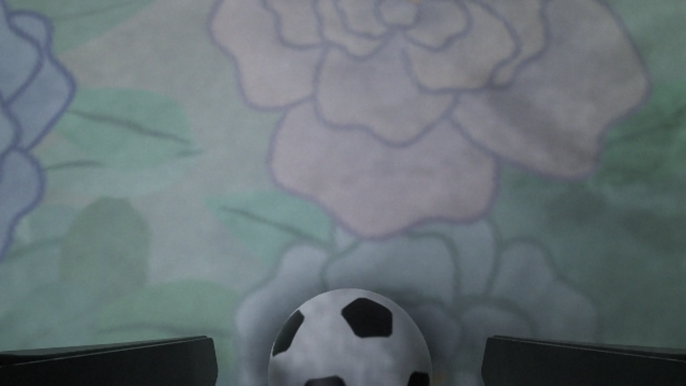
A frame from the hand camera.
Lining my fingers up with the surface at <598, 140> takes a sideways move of 6.9 cm to the right.
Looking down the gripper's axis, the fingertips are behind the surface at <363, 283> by 1.9 cm.
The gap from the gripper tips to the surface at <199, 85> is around 8.5 cm.
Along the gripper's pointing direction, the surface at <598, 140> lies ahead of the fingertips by 4.4 cm.
